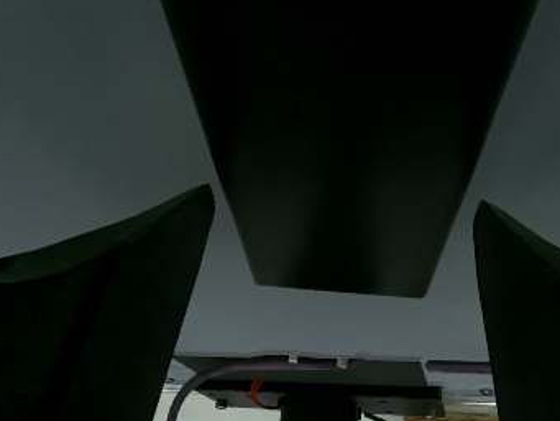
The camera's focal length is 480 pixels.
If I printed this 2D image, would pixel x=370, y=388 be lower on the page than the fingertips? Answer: Yes.
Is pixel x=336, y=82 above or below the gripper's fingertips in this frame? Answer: Pixel x=336, y=82 appears above the gripper's fingertips in the frame.
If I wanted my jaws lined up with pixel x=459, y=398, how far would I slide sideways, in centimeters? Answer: Roughly 10.1 centimeters right for pixel x=459, y=398.
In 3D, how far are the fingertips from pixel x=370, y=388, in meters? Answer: It measures 0.272 meters.
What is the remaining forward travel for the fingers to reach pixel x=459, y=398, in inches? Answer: 0.7 inches ahead.
